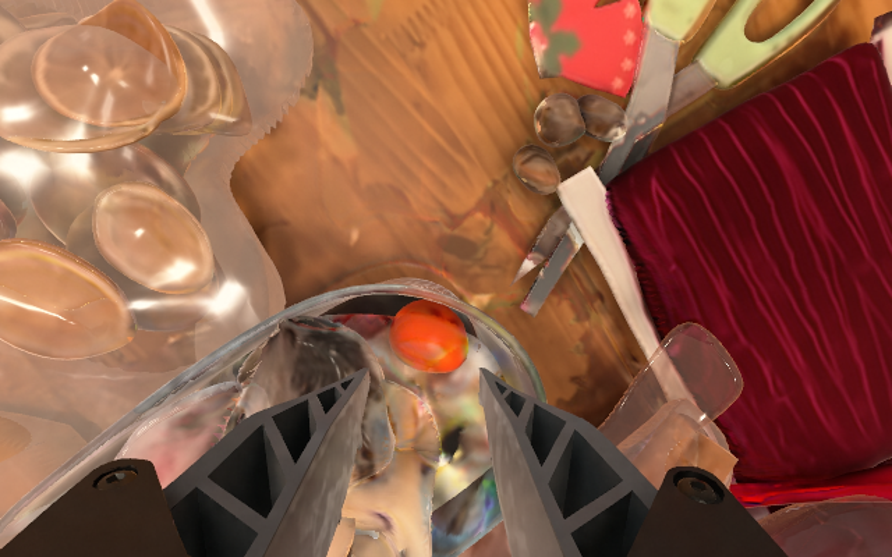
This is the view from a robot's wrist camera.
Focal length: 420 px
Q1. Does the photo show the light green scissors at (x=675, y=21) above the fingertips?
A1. Yes.

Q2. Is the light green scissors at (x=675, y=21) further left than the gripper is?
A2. No.

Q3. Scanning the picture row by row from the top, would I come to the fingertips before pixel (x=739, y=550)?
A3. Yes.

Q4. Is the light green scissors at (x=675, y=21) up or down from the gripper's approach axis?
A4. It's up.

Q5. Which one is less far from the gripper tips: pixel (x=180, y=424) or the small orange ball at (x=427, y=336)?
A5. That's the small orange ball at (x=427, y=336).

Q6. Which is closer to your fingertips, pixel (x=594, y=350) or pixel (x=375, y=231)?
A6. Closer one's pixel (x=375, y=231).

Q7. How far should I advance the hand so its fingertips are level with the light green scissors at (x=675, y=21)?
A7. Still 4 inches.

